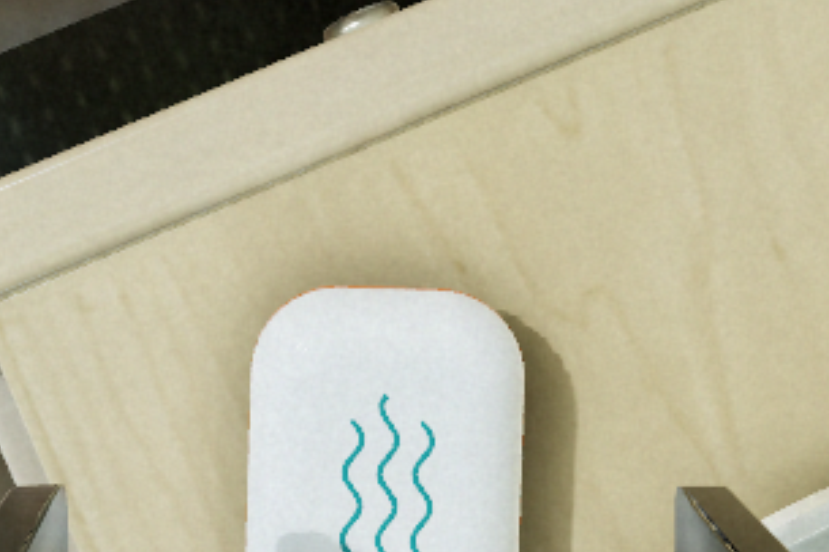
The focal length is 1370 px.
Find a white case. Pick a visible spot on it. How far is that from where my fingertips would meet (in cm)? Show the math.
Where the fingertips would meet: pixel (367, 532), depth ≈ 18.3 cm
White case: pixel (403, 387), depth ≈ 21.4 cm
Forward = object depth − fingertip depth = 21.4 − 18.3 = 3.1 cm
Right of the fingertips ≈ 0.6 cm
Down from the fingertips ≈ -1.3 cm
Distance = √(forward² + right² + down²) = √(3.1² + 0.6² + (-1.3)²) = 3.4 cm
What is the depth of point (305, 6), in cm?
96.3
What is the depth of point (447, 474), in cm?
21.4
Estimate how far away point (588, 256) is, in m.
0.24
